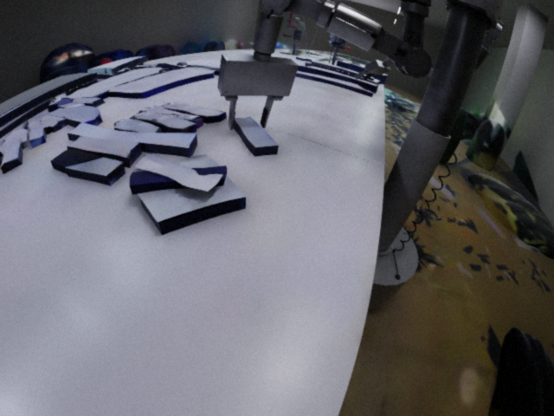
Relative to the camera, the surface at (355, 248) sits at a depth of 353 mm.
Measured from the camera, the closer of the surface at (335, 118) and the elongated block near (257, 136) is the elongated block near (257, 136).
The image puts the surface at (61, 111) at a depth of 581 mm.
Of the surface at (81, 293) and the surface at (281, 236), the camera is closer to the surface at (81, 293).
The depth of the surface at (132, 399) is 153 mm.
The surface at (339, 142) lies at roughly 650 mm from the camera.
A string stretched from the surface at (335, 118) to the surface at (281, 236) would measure 627 mm.
